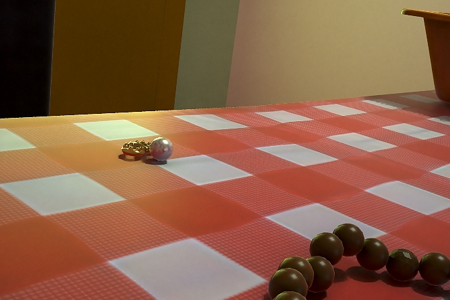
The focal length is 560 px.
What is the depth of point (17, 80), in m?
0.54
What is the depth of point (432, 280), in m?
0.13
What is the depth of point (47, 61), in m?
0.56
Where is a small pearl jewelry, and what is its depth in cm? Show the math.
Pixel: (164, 148)
Edges: (121, 148), (173, 148)
Size in pixels = 173 - 121 = 52 px
True size: about 1.8 cm
Depth = focal length * true size / size in pixels = 560 * 1.8 / 52 = 19.4 cm
